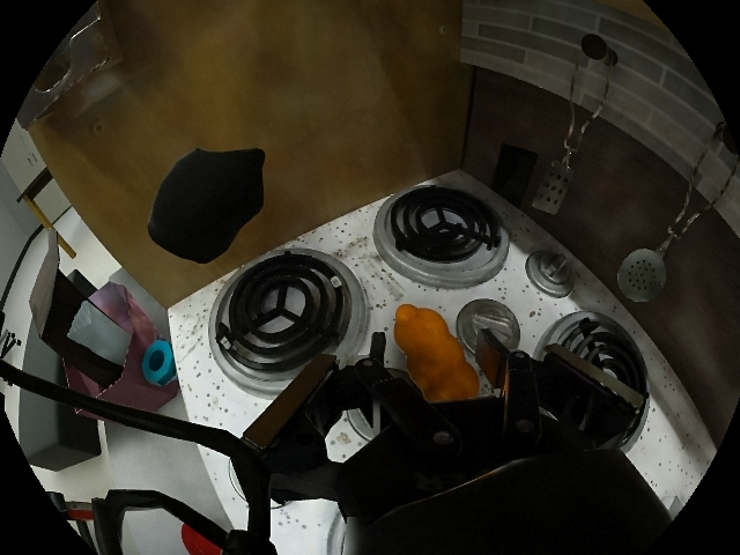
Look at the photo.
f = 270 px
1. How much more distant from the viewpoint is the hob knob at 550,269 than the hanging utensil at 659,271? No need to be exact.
0.09 metres
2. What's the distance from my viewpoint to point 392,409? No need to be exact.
0.08 metres
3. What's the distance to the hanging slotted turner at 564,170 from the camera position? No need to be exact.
0.15 metres
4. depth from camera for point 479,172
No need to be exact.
0.30 metres
